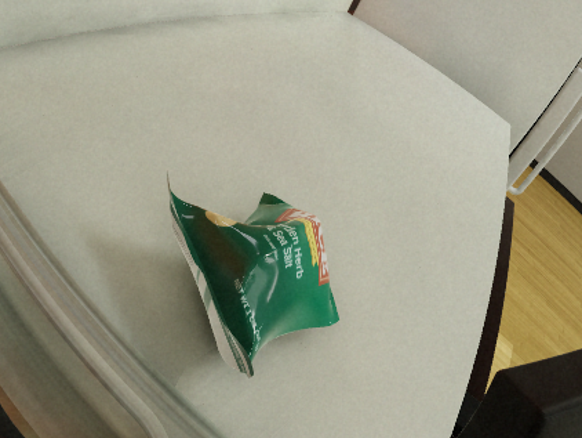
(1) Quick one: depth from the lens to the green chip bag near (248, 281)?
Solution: ~8.7 inches
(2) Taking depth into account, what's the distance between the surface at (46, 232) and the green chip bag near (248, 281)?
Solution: ~6.2 inches
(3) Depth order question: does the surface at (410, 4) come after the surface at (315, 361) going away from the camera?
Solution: yes
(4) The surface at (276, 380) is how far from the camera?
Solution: ~10.4 inches
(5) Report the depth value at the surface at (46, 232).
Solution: ~10.1 inches
